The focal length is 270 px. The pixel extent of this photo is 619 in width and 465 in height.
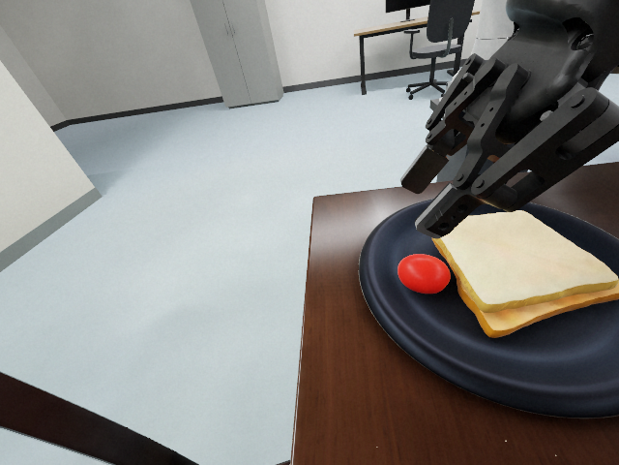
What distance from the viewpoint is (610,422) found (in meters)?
0.171

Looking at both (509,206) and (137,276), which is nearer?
(509,206)

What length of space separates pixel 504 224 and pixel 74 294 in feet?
6.506

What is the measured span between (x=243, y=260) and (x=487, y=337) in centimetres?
139.8

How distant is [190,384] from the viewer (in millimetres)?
1023

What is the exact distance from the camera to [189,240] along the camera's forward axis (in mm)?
1756

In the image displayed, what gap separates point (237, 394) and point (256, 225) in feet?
3.327

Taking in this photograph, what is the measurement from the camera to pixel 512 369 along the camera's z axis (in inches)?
7.71

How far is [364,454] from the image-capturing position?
18.2 centimetres

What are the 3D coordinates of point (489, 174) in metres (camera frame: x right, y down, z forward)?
(0.093, -0.030, 0.139)

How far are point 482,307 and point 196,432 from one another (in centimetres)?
102.9

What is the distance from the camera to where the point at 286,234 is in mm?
1631

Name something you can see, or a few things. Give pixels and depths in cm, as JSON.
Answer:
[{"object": "white bread slice", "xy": [488, 245], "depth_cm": 25.9}, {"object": "wooden dining chair", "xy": [89, 437], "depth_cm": 26.8}, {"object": "tomato", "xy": [413, 273], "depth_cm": 25.0}]

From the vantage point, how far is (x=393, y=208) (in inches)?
15.36

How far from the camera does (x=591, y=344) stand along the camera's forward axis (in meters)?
0.204

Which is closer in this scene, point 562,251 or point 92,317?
point 562,251

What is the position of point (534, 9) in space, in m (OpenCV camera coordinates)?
(0.107, -0.106, 0.128)

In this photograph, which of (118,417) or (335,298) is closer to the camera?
(335,298)
